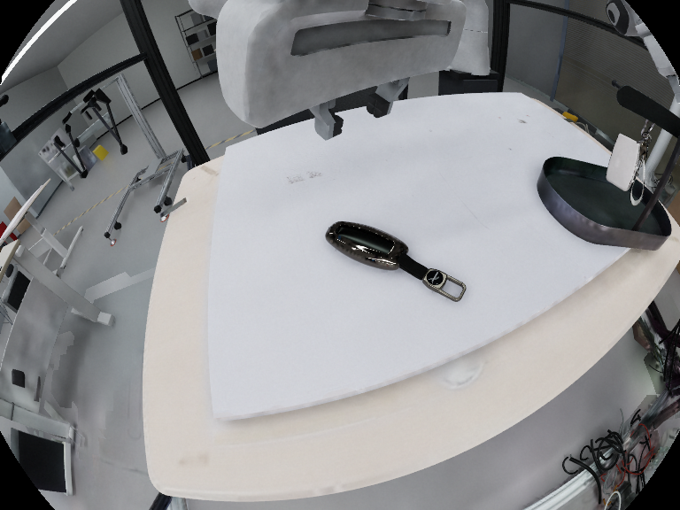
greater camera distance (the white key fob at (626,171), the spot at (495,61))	The spot at (495,61).
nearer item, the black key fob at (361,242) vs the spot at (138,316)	The black key fob at (361,242).
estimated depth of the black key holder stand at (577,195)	0.274 m.
